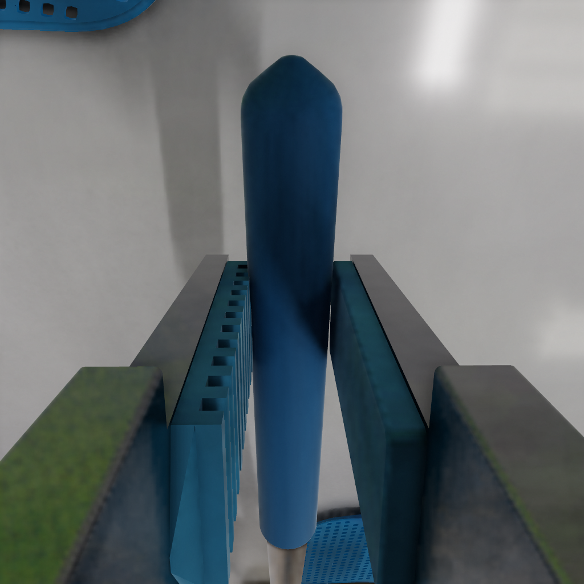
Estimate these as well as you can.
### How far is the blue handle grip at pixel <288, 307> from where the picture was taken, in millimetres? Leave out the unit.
77

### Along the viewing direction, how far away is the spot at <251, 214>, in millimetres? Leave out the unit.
71

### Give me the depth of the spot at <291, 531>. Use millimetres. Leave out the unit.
111

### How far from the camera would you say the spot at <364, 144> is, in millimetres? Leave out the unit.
134

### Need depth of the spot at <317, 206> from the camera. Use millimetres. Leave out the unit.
69

